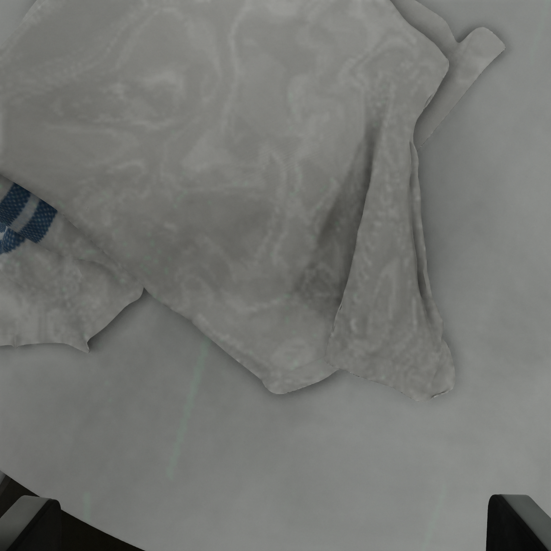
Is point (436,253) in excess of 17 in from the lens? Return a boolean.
false
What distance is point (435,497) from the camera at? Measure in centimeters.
approx. 28.5 cm
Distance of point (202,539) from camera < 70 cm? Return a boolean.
true
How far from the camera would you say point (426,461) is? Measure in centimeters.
approx. 28.5 cm
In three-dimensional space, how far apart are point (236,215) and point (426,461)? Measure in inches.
approx. 6.0 in
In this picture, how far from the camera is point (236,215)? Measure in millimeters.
approx. 258 mm
